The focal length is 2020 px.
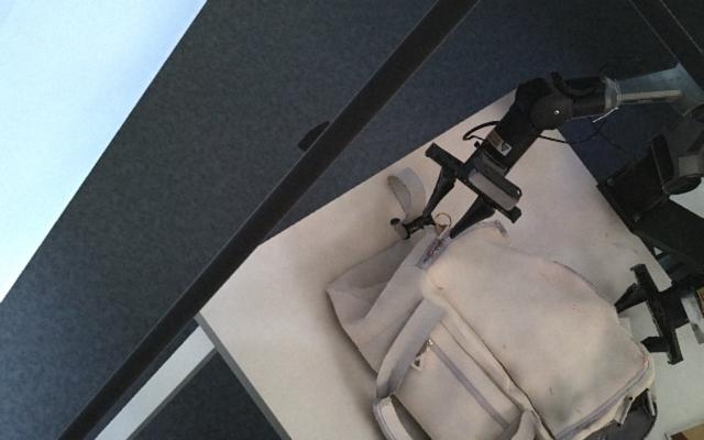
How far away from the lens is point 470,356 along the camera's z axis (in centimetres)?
292.9

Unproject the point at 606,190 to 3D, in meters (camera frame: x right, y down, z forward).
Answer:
(0.413, -0.047, 3.280)

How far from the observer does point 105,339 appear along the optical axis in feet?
12.01

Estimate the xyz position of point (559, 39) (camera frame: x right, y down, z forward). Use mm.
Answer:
(452, -395, 4410)

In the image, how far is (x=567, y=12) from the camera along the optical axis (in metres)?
4.45

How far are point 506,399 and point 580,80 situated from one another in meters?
0.48

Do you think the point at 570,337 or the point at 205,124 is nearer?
the point at 570,337

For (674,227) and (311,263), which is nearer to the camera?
(311,263)

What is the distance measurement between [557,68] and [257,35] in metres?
0.70

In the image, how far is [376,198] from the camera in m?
3.11

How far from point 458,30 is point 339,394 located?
5.042 feet

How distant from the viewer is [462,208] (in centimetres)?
316.6

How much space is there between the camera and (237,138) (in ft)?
12.99

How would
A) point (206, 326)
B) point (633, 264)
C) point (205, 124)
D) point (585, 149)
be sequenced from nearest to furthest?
1. point (206, 326)
2. point (633, 264)
3. point (205, 124)
4. point (585, 149)

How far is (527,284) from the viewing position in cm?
296.0

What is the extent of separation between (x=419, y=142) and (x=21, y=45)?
250.2cm

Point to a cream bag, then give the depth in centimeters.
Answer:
(570, 382), 295.5 centimeters

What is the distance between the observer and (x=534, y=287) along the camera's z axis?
2961 millimetres
